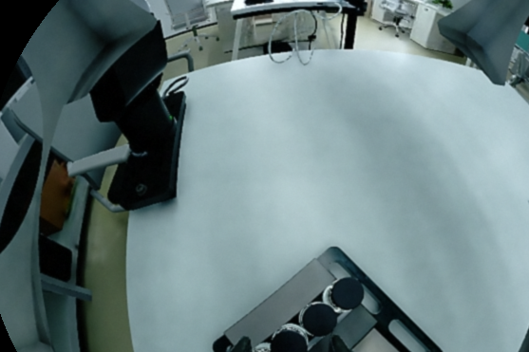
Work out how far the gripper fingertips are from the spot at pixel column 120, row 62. 22.3 centimeters.
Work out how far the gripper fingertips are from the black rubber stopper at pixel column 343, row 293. 4.1 centimeters.
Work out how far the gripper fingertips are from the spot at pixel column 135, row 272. 18.0 centimeters.
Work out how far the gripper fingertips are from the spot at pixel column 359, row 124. 25.9 centimeters.
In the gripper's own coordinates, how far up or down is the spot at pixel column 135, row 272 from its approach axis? Down: 2.8 centimeters.
